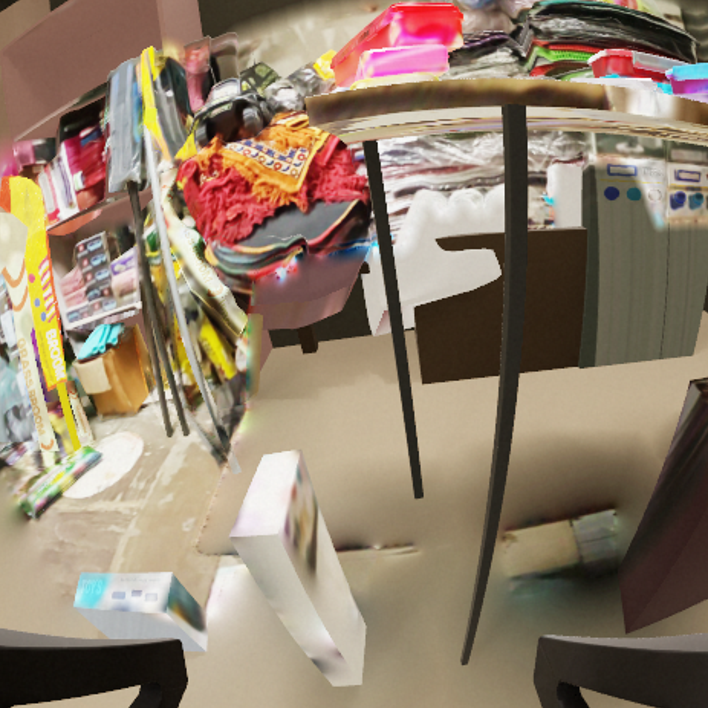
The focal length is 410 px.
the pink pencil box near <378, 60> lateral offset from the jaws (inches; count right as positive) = +0.2
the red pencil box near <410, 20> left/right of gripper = right
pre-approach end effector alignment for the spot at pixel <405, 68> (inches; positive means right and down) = (+1.1, -14.2)
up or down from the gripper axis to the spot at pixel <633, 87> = up
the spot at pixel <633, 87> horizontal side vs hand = right
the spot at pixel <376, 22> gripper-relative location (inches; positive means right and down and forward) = (+0.1, -16.6, +5.5)
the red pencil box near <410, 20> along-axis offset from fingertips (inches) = 4.9
